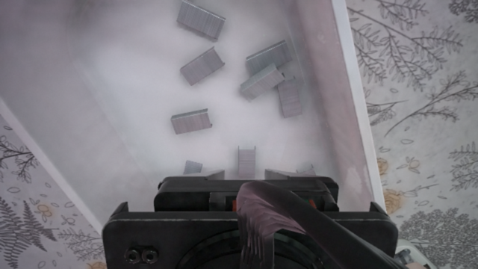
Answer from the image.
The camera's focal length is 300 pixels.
Compute the depth of the spot at pixel [193, 141] in camera coordinates. Use a full sentence.
From the lens, the spot at pixel [193, 141] is about 223 millimeters away.
How much should the claw move across and up or down to aim at the spot at pixel [139, 192]? Use a full sentence.
To face the spot at pixel [139, 192] head-on, the hand should translate 78 millimeters to the left and 16 millimeters down.
The spot at pixel [193, 141]: left or right of the hand? Use a full sentence.
Compared with the jaws, the spot at pixel [193, 141] is off to the left.
Am I to the right of the spot at pixel [16, 173], meaning I should slide left? Return a boolean.
True
how far ahead along the gripper direction is the grey staples seen at [246, 169]
Use a full sentence.
Along the tool axis, the grey staples seen at [246, 169] sit beyond the tool tip by 23 millimeters.
How far forward is the spot at pixel [16, 173], measured from the fingertips along where the gripper points? Use a full sentence.
The approach depth from the fingertips to the spot at pixel [16, 173] is about 35 millimeters.
